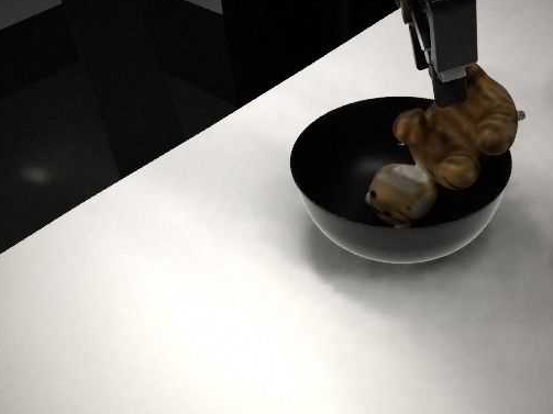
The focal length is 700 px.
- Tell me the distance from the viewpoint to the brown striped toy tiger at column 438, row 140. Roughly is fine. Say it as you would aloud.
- Fifty-three centimetres
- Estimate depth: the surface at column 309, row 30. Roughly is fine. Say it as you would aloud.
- One hundred twenty-seven centimetres
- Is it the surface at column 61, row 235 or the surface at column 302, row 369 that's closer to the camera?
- The surface at column 302, row 369
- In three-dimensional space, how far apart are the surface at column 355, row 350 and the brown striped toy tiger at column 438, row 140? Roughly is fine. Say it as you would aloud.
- Seventeen centimetres
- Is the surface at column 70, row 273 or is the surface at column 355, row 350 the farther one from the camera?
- The surface at column 70, row 273
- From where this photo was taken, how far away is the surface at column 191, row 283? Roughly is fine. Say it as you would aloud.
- Fifty-five centimetres
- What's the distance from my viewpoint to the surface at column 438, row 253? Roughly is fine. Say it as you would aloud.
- Fifty-one centimetres
